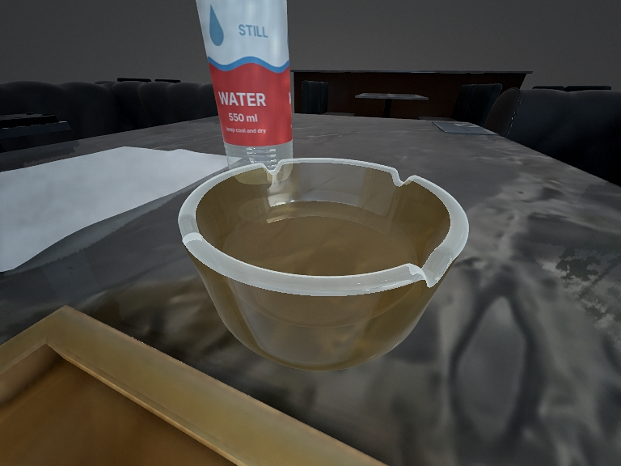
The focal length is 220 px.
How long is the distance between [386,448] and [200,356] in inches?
2.45

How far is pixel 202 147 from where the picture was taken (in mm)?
323

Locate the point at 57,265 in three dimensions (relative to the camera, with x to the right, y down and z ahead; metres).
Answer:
(-0.129, 0.017, 0.112)

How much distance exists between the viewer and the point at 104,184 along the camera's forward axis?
196 mm

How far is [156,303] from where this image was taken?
9.4 cm

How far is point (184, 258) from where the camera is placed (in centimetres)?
11.8

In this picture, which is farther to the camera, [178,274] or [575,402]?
[178,274]

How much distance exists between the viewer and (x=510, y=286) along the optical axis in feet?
0.346

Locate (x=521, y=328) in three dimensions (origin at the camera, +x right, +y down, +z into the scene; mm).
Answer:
(83, 38, 87)

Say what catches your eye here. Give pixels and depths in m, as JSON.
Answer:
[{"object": "white sheet", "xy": [44, 210], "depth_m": 0.155}, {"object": "glass ashtray", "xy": [284, 281], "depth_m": 0.049}]

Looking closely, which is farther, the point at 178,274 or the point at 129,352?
the point at 178,274

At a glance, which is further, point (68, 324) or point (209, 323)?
point (209, 323)

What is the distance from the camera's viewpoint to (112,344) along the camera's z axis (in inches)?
2.34

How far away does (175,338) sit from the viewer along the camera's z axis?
0.081m

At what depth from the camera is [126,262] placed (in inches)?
4.53

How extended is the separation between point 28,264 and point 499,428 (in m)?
0.206

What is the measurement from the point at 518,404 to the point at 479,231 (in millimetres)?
107

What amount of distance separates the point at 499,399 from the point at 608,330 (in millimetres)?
64
